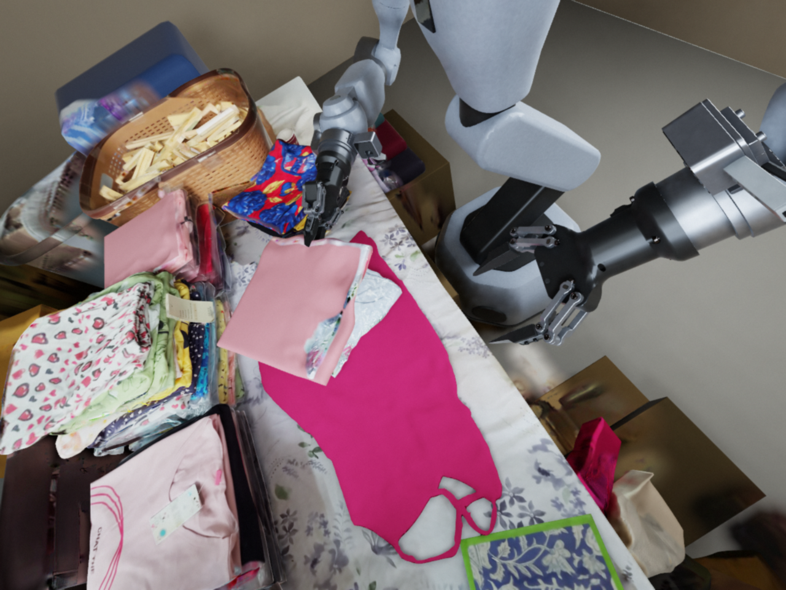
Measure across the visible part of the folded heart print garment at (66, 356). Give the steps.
Real size ≈ 31.4 cm
Edge pixels: (1, 401), (146, 303)
Apparent size = √((146 - 1)² + (401 - 303)²) = 175 px
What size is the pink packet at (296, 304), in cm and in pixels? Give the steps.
Real size ≈ 21.8 cm
Edge pixels: (273, 366), (321, 239)
Apparent size = √((321 - 273)² + (366 - 239)²) = 136 px
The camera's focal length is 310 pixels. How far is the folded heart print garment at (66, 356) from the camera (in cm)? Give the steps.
Distance from the camera = focal length × real size / apparent size = 310 × 31.4 / 175 = 55.6 cm
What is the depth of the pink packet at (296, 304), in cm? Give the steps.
Distance from the camera = focal length × real size / apparent size = 310 × 21.8 / 136 = 49.7 cm
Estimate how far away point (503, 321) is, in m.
1.257
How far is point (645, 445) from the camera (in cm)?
91.1
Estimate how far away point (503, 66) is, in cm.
53.6
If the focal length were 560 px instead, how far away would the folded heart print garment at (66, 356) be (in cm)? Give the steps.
Distance from the camera = focal length × real size / apparent size = 560 × 31.4 / 175 = 100.5 cm
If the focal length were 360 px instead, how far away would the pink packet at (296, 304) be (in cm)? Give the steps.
Distance from the camera = focal length × real size / apparent size = 360 × 21.8 / 136 = 57.7 cm
